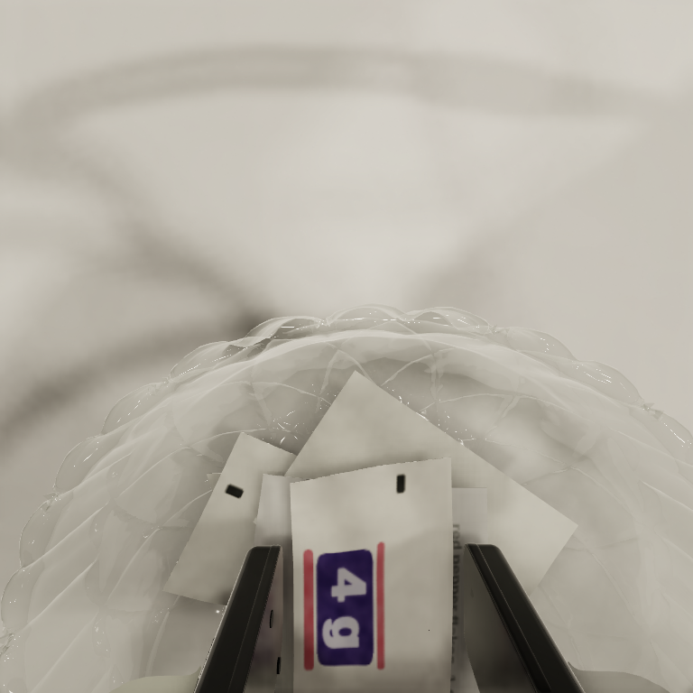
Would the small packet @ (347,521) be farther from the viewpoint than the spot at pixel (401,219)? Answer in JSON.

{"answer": false}

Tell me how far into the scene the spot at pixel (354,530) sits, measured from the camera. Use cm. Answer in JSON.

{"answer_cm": 9.4}

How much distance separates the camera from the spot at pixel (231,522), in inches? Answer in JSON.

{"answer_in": 4.0}

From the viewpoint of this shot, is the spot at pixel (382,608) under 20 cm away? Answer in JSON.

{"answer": true}

